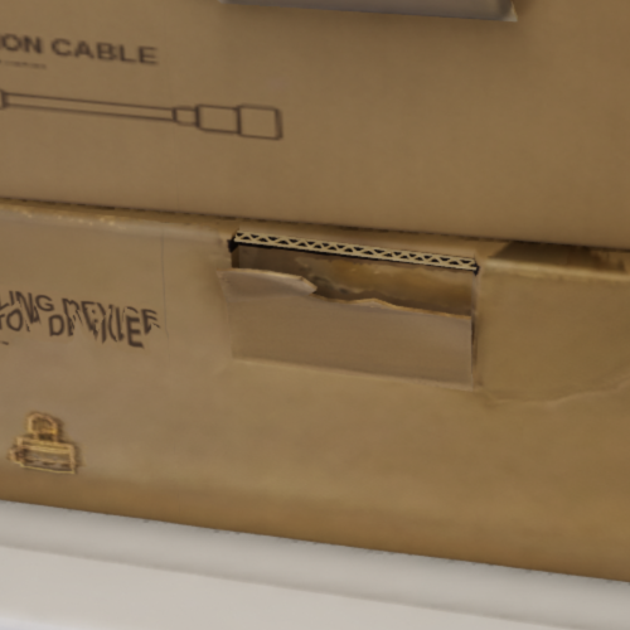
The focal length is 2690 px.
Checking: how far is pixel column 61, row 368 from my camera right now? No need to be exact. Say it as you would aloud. Sixty-eight centimetres
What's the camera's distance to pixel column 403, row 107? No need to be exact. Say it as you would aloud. Sixty-one centimetres
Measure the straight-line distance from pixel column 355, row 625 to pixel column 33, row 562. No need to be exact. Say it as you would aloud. Eight centimetres
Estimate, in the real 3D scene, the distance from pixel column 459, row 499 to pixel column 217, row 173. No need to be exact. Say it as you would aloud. Eleven centimetres
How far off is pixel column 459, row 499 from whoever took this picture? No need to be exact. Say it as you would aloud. Sixty-eight centimetres
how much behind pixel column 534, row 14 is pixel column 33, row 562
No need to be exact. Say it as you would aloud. Ten centimetres
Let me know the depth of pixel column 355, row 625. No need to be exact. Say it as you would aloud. Sixty-seven centimetres
